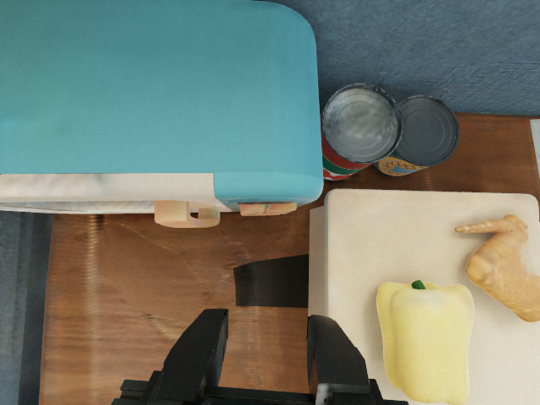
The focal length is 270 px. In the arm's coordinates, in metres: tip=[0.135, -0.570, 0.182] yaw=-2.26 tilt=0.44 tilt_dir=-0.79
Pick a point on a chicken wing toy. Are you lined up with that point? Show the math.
Chicken wing toy: pixel (508, 266)
Spot straight below the gripper: (261, 273)
Error right in the image: about 0.145 m
Error up in the image: about 0.024 m
Image right, in the arm's axes = (cos(yaw), sin(yaw)) = (cos(-2.26), sin(-2.26)) = (-0.636, -0.772)
Image up, in the arm's axes = (-sin(yaw), cos(yaw)) = (0.772, -0.636)
Move = error right * image right + error up * image up = 0.145 * (-0.636, -0.772) + 0.024 * (0.772, -0.636) = (-0.074, -0.127) m
New position = tip + move = (0.135, -0.570) + (-0.074, -0.127) = (0.061, -0.697) m
Length of the move = sqrt((-0.074)^2 + (-0.127)^2) = 0.147 m
Lined up (within 0.02 m)? 0.147 >= 0.02, so no
